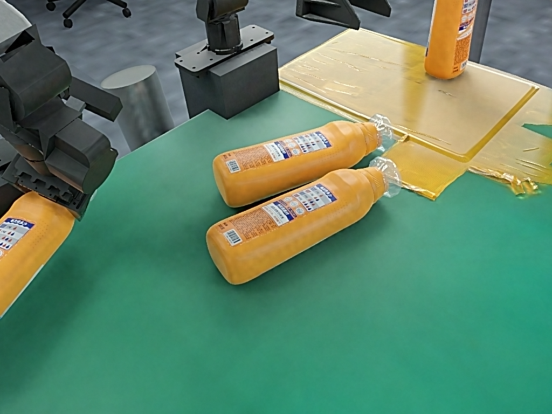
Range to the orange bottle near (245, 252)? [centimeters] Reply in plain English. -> Roughly 63.4 cm from the viewpoint.
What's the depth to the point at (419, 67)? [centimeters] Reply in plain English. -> Roughly 105.2 cm from the viewpoint.
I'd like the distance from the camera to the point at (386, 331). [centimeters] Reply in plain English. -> The camera is 61.1 cm from the point at (386, 331).
